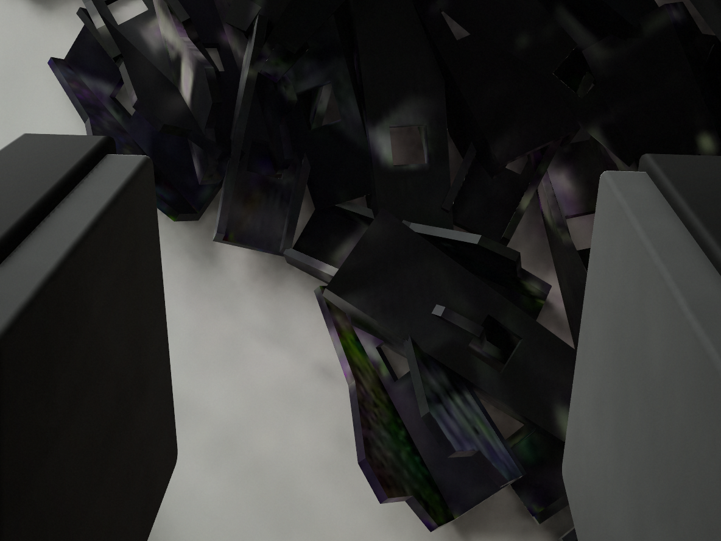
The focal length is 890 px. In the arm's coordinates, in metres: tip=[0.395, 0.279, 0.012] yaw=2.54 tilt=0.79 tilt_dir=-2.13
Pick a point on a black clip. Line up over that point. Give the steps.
Black clip: pixel (398, 97)
Spot straight below the gripper: (396, 459)
Error right in the image ≈ -0.002 m
Error up in the image ≈ 0.063 m
Image right, in the arm's axes = (cos(yaw), sin(yaw)) = (cos(2.54), sin(2.54)) = (-0.824, 0.566)
Image up, in the arm's axes = (-sin(yaw), cos(yaw)) = (-0.566, -0.824)
Move = error right × image right + error up × image up = -0.002 × (-0.824, 0.566) + 0.063 × (-0.566, -0.824) = (-0.034, -0.053) m
Target = tip + move = (0.395, 0.279) + (-0.034, -0.053) = (0.361, 0.226) m
Length of the move = √((-0.034)² + (-0.053)²) = 0.063 m
Already lined up (within 0.02 m)? 0.063 ≥ 0.02, so no
